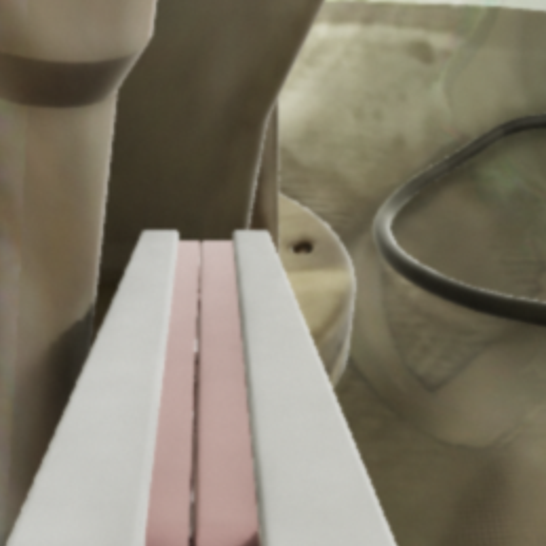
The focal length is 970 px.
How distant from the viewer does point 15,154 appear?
65 millimetres

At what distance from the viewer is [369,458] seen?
0.26 m

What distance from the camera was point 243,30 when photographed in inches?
4.24

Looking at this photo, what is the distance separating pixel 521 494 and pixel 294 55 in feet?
0.57

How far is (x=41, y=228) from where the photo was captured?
2.69 inches

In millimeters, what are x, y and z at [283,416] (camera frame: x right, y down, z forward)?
(1, 8, 53)

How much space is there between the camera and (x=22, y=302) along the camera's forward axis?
0.07m

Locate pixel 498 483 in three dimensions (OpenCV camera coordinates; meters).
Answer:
(0.059, 0.056, 0.254)

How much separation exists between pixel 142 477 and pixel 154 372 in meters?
0.01

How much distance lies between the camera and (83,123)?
66mm

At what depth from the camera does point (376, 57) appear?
1.370 feet

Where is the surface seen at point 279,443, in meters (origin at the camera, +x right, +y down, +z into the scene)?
(0.000, 0.009, 0.050)

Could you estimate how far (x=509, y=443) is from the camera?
0.886 ft

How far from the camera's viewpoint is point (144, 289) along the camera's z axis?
7.5 centimetres
